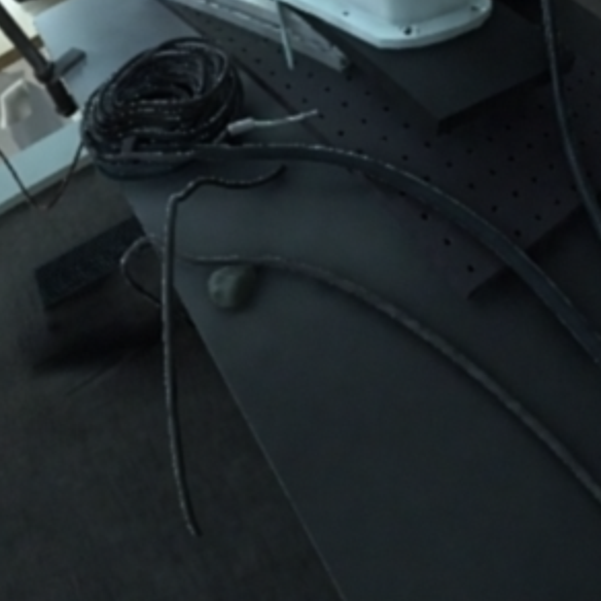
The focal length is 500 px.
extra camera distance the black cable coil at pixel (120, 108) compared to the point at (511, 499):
4 inches.
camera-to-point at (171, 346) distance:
10 inches.
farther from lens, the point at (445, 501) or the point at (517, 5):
The point at (517, 5).
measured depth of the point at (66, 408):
44 inches.
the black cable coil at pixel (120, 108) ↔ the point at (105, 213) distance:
43 inches.
